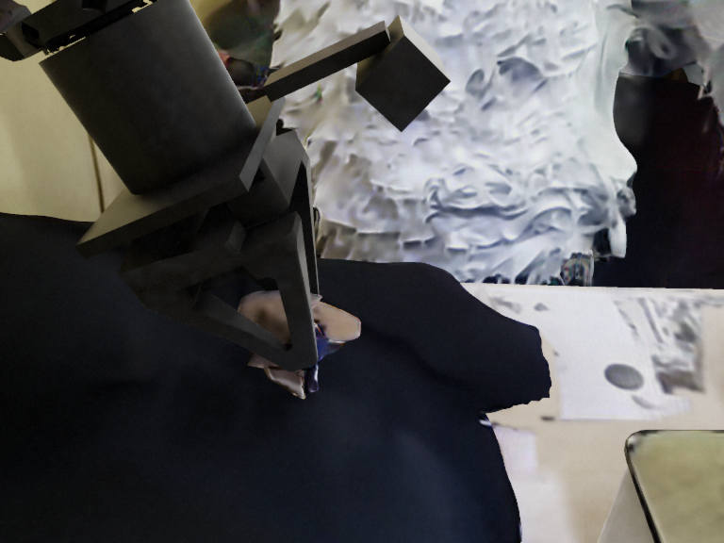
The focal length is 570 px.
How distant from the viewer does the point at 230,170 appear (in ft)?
0.624

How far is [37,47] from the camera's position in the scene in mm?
183

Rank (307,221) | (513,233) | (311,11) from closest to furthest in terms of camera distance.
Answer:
(307,221)
(513,233)
(311,11)

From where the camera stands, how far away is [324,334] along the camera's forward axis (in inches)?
10.93

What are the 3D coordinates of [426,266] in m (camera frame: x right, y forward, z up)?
(0.049, 0.429, 0.004)

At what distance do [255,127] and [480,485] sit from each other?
193 millimetres

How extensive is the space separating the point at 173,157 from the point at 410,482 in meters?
0.169

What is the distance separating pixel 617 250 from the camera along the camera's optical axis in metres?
0.743

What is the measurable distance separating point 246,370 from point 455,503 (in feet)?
0.410

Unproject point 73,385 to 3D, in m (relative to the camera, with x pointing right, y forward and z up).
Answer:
(-0.142, 0.280, -0.056)

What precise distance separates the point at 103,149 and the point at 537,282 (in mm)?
647

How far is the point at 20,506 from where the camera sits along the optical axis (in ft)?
0.749

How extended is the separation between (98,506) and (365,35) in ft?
0.694

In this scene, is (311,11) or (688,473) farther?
(311,11)

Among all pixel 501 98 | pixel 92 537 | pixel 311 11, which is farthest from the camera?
pixel 311 11

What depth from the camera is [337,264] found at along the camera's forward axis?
1.397ft

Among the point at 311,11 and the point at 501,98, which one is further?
the point at 311,11

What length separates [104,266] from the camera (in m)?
0.370

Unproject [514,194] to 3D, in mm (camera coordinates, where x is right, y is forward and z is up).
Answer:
(189, 706, 95)

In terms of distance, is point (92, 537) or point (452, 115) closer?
point (92, 537)

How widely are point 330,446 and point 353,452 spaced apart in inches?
0.44

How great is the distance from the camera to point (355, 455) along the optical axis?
26.0cm

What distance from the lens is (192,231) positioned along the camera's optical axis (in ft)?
0.771
